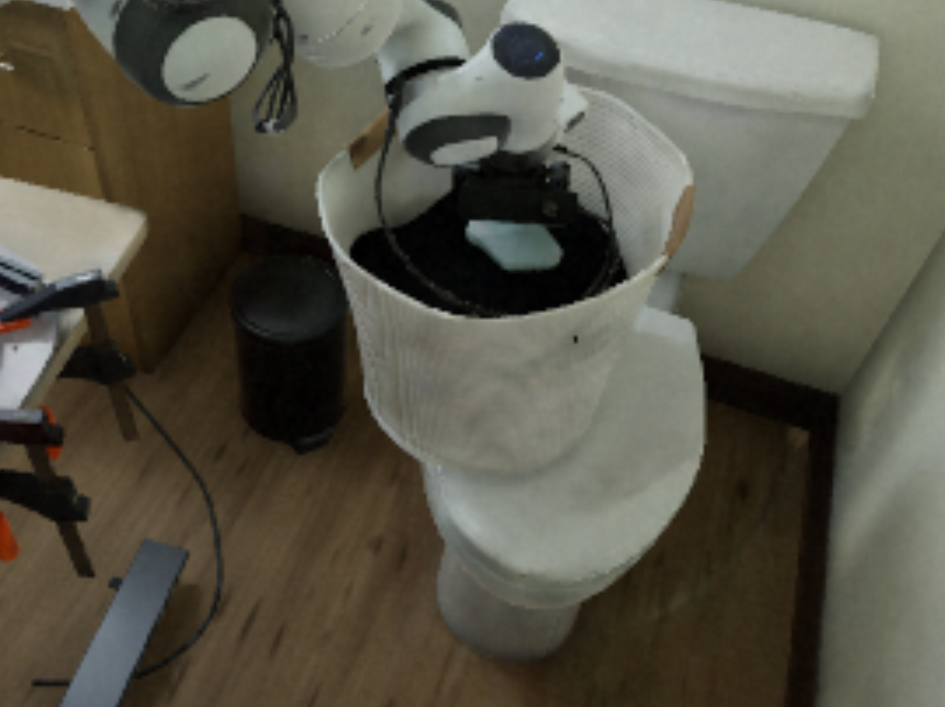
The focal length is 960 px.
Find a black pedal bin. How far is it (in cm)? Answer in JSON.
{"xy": [285, 376], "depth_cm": 162.5}
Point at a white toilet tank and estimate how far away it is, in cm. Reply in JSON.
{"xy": [712, 47], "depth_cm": 125.4}
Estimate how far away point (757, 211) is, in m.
1.39
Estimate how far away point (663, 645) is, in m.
1.52
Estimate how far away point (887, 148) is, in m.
1.40
